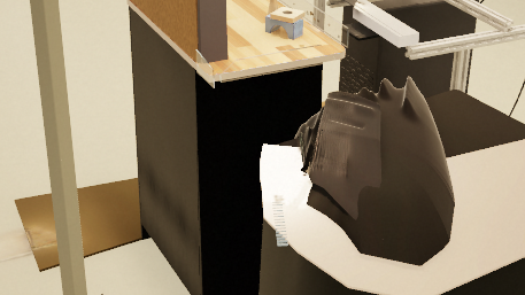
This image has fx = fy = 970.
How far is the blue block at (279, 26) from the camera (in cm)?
168.5
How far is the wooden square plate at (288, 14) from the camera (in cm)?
164.9
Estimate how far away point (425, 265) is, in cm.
115.4
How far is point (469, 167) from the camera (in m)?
1.371
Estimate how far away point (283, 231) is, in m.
1.210
